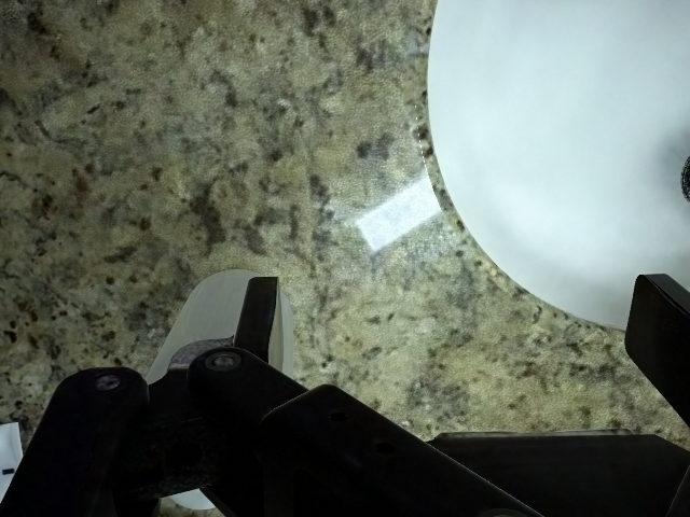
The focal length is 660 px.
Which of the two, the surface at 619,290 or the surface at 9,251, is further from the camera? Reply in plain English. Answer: The surface at 619,290, by depth.
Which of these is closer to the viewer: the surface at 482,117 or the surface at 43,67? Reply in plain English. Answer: The surface at 43,67, I think.
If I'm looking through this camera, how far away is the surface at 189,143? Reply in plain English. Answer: 34.8cm, roughly.
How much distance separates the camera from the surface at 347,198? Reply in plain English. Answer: 36.0cm from the camera.
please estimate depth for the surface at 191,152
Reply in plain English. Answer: About 34.9cm from the camera.
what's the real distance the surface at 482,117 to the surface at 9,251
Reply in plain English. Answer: I'd say 31.4cm.
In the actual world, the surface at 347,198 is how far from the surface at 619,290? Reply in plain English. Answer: It's about 25.7cm.
